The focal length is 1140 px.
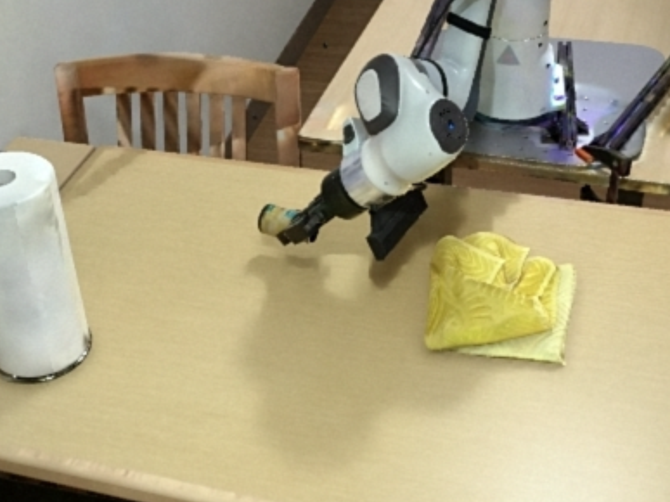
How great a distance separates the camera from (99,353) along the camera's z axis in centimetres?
158.5

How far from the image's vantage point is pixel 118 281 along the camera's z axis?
1723 millimetres

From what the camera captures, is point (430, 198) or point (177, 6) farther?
point (177, 6)

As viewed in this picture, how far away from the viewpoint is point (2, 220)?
1.385 meters

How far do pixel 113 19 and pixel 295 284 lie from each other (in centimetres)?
109.3

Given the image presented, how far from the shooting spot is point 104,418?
147.9 centimetres

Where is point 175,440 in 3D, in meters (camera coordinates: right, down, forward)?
(-0.203, 0.242, 1.442)

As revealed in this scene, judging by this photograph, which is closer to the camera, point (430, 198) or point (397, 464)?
point (397, 464)

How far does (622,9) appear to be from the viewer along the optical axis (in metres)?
2.431

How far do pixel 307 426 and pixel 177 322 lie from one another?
0.948 ft

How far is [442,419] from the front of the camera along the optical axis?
146.2cm

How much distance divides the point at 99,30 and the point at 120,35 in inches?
4.38

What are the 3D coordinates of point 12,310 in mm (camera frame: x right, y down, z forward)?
(-421, 78, 1466)

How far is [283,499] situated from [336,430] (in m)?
0.132

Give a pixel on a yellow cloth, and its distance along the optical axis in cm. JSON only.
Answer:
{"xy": [471, 295], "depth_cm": 155.6}

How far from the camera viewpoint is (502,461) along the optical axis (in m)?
1.401

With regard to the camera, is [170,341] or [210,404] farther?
[170,341]

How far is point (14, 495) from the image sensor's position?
176.4 cm

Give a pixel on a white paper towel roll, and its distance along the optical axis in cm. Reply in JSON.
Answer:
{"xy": [32, 326], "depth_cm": 148.5}
